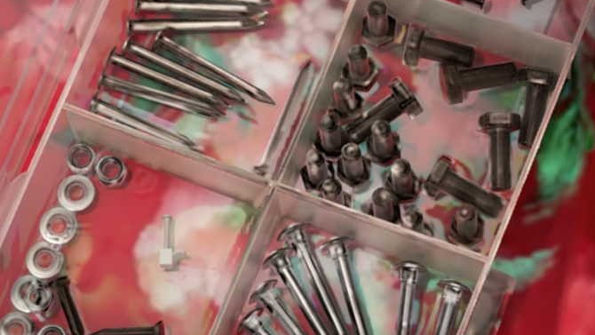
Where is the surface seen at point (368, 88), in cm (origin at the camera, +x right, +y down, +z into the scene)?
(2.3, -2.6, 119.9)

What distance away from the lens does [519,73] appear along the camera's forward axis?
1194 millimetres

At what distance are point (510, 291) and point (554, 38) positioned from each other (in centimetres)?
8.3

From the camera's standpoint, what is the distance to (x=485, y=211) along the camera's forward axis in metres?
1.183

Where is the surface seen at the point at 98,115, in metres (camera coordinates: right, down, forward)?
(-0.064, -0.016, 1.172)

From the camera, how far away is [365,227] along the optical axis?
1.167 metres

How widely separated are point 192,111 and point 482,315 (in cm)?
12.4

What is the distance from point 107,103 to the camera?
3.942ft

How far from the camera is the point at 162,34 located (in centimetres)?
120.7

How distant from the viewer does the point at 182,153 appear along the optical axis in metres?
1.167

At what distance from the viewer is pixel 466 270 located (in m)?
1.172

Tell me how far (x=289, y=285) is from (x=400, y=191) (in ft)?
0.155

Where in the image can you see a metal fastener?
(380, 138)

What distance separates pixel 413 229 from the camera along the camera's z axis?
3.829ft

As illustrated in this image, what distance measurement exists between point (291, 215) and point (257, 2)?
0.245 feet
